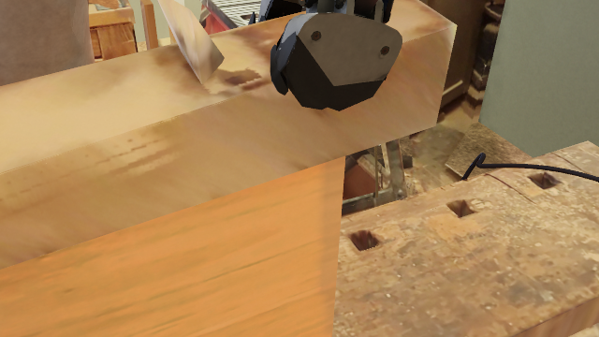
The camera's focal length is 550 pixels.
Input: camera to point (22, 94) distance pls
[inches]
Output: 10.2 inches or so.
Input: Which sits closer to the camera, point (254, 113) or the black cord at (564, 170), in this frame?
Output: Point (254, 113) is the nearer one.
Input: Is the distance from the camera to point (51, 21) greater than the distance to point (328, 95)? Answer yes or no.
Output: yes
Input: Depth of point (115, 106) from the viewer? [inches]
Output: Approximately 10.1 inches.
